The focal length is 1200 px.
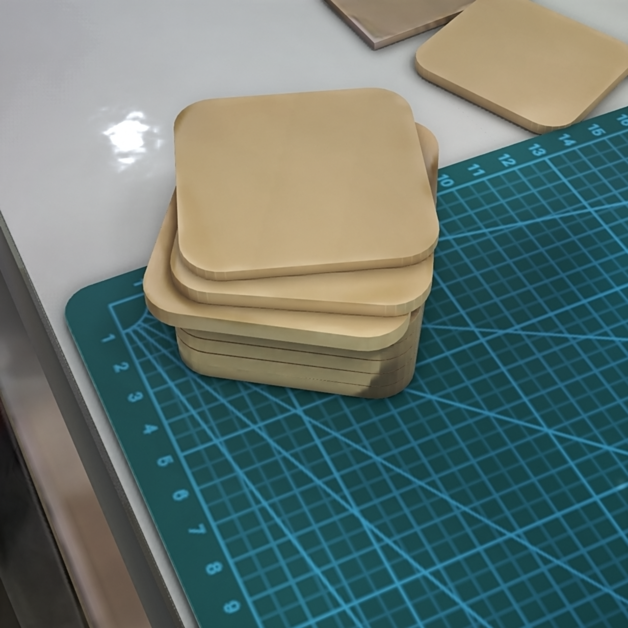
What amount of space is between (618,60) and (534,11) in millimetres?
34

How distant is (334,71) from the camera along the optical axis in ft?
1.23

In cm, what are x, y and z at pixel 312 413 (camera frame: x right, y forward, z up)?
(0.0, 28.7, -2.4)

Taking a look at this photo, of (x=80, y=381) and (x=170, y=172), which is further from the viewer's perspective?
(x=170, y=172)

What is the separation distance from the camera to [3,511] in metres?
1.15

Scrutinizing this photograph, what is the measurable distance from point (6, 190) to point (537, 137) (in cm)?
15.3

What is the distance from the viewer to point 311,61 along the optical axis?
37.8 centimetres

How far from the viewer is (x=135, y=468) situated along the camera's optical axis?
0.910ft

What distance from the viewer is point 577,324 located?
0.30 metres

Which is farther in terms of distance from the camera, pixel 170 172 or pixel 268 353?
pixel 170 172

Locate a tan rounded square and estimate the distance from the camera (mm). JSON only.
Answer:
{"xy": [362, 326], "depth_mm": 265}

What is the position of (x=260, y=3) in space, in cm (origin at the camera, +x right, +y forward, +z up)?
(-1.8, 39.8, 10.3)

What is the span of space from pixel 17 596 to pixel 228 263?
103.0 cm

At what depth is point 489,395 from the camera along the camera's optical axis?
0.29 metres

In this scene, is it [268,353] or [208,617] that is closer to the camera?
[208,617]

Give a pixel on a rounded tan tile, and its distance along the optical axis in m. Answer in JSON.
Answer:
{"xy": [548, 57], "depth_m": 0.372}

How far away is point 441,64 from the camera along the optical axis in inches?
14.57

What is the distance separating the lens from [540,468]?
0.28m

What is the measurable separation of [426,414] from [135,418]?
0.07m
